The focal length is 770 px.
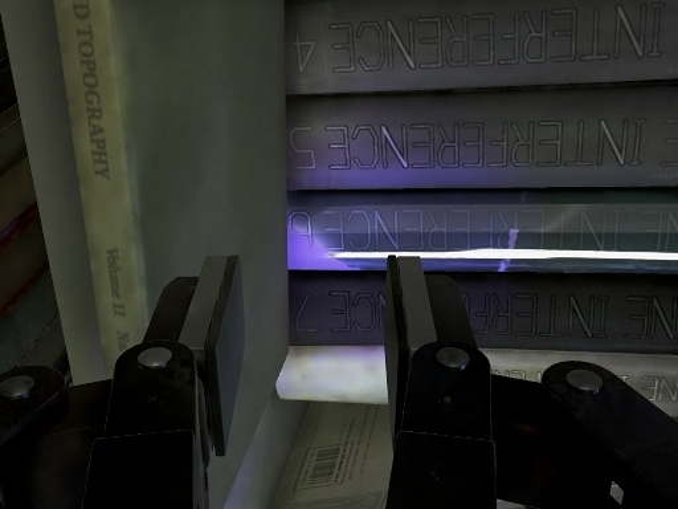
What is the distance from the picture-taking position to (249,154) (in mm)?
274

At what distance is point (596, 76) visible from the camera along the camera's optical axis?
299 mm

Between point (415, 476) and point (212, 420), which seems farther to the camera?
point (212, 420)

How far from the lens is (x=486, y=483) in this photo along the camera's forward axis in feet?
0.282

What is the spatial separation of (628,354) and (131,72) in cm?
27.3

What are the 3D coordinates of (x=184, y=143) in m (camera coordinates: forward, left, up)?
(0.210, 0.042, 0.030)

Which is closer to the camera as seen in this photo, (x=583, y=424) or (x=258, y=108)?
(x=583, y=424)

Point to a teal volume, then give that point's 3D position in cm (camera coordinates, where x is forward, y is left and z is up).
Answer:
[572, 240], at (32.7, -10.0, 0.6)

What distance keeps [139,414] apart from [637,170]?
0.260 m

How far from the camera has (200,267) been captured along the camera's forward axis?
0.232 meters

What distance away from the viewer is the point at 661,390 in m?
0.359

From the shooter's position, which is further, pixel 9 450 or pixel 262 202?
pixel 262 202

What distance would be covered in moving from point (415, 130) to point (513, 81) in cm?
4.3

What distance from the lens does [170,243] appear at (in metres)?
0.208

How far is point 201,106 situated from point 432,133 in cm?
12.4

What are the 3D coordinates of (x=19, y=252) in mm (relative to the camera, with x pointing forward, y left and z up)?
(451, 188, 1)

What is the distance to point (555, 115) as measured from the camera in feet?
1.003

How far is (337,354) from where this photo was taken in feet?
1.264
